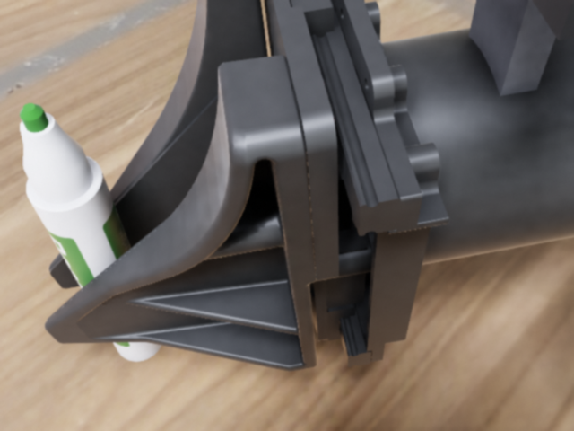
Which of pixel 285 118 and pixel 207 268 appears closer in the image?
pixel 285 118

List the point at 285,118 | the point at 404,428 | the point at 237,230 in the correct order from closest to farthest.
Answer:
the point at 285,118
the point at 237,230
the point at 404,428

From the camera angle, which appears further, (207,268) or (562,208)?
(207,268)

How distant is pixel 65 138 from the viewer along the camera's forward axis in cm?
13.1

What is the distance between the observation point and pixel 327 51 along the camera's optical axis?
114 mm

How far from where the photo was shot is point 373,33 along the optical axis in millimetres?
105

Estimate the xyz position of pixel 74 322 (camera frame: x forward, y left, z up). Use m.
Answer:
(0.172, 0.061, -0.031)

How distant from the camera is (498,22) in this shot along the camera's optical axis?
0.12 m

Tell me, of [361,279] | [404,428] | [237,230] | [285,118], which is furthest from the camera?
[404,428]

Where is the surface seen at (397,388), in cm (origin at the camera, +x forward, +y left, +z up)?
(20.7, -3.9, -6.0)

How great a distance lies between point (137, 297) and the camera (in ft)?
0.54

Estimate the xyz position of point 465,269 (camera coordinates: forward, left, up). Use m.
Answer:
(0.238, -0.072, -0.022)

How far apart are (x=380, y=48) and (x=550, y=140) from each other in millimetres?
48

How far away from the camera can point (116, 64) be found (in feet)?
1.04

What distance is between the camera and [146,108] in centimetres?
29.6

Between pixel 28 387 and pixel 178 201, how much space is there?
0.306ft

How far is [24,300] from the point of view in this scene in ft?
0.75

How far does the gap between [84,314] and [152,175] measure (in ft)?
0.14

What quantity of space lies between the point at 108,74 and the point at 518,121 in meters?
0.24

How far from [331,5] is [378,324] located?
0.08m

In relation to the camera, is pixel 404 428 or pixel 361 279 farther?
pixel 404 428

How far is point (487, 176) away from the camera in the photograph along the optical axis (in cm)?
12.7
